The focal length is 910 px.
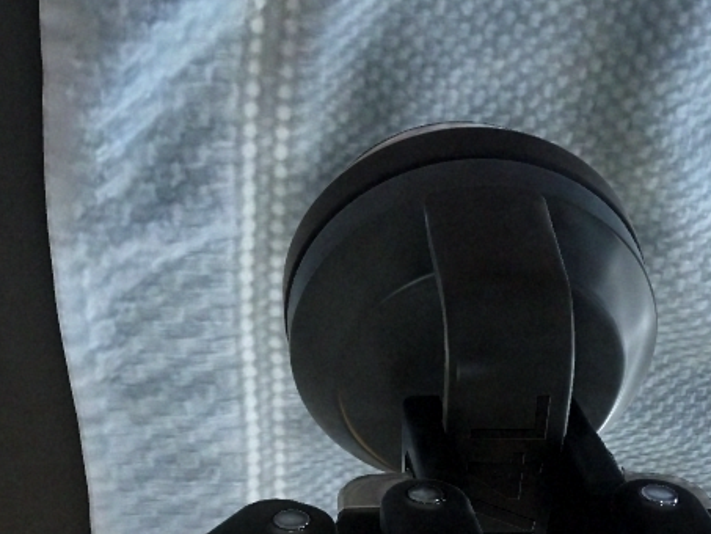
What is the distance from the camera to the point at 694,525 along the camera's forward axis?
0.114 metres

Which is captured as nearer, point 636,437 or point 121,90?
point 121,90

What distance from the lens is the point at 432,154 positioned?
0.177 meters

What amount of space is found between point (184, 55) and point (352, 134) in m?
0.048

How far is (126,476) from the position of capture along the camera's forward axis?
294 mm

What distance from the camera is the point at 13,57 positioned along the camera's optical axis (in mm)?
233

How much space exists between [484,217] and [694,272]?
0.412ft

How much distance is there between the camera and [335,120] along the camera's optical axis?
0.241 metres

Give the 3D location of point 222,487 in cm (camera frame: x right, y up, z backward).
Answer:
(-4.4, -7.3, -29.8)

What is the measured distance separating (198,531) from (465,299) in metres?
0.202

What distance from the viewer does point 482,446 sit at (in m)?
0.145

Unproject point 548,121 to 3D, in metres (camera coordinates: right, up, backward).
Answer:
(0.051, 0.038, -0.243)

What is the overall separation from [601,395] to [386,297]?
0.048m

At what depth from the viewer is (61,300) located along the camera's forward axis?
262mm

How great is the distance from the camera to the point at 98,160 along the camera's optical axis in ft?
0.787

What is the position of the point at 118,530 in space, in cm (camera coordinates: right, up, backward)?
(-8.1, -9.0, -30.5)

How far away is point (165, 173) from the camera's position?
9.62 inches

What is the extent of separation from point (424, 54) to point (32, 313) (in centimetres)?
13.8
